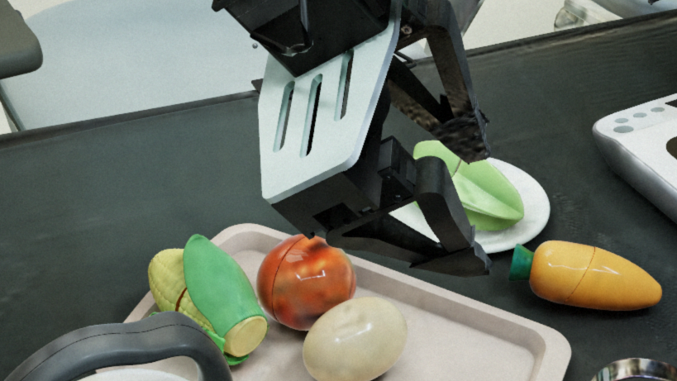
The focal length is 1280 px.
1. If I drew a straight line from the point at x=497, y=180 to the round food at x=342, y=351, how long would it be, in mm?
Roughly 172 millimetres in a straight line.
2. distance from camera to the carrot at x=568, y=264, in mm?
It's roughly 703 millimetres from the lens.
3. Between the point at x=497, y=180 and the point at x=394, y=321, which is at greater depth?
Probably the point at x=497, y=180.
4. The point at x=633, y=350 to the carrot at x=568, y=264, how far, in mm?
Best guess: 58 millimetres.
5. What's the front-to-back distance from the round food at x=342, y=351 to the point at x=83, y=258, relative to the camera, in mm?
That's about 112 millimetres.
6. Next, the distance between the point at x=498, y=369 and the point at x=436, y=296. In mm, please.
I'd say 57 millimetres.
